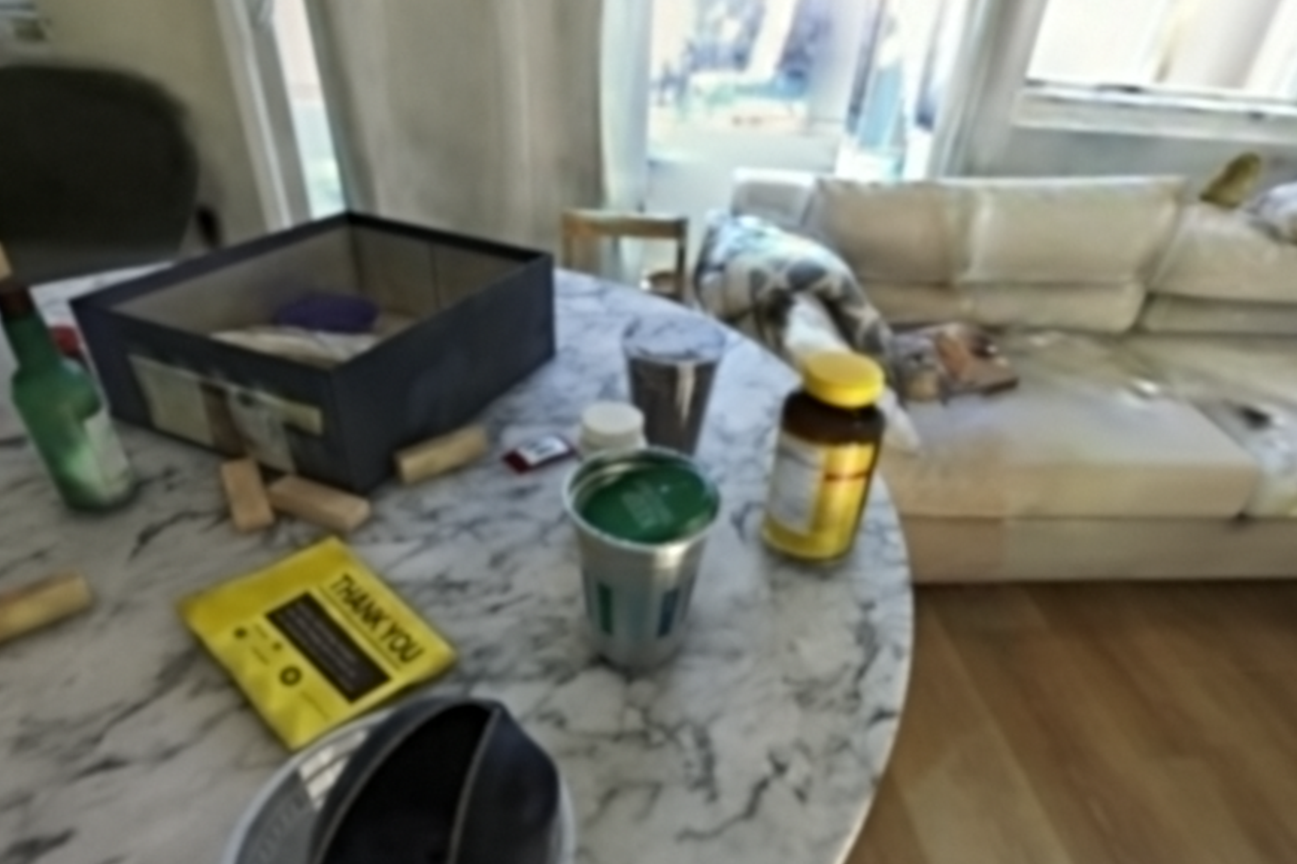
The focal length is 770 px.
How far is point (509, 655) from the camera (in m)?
0.499
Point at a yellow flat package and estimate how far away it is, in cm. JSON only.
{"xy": [296, 657], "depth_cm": 46.3}
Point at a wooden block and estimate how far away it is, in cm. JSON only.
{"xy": [55, 588], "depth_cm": 48.2}
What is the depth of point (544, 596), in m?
0.545
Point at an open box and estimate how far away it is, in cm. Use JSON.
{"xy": [464, 321], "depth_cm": 66.6}
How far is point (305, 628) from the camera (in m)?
0.480
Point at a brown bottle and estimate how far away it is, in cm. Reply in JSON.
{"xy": [826, 481], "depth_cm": 54.4}
